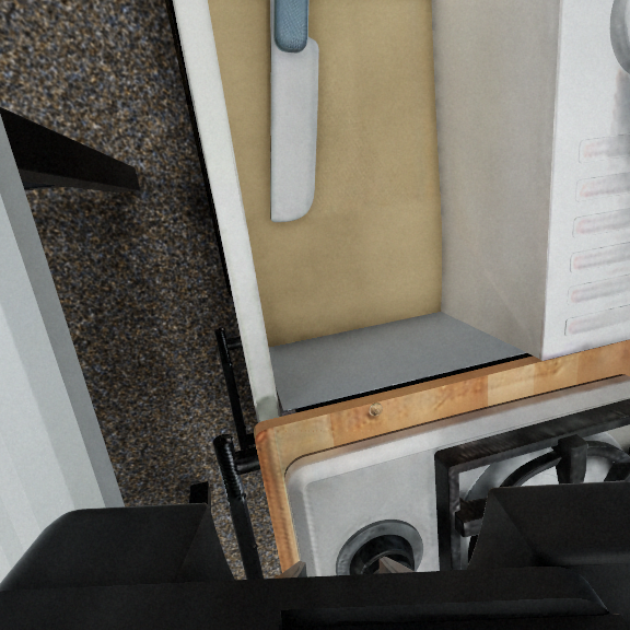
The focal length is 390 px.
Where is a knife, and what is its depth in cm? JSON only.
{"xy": [291, 171], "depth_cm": 24.9}
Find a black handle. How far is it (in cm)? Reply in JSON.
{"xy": [236, 496], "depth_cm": 29.1}
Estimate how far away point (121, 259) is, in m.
0.641
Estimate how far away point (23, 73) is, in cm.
54.8
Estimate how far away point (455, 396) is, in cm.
20.8
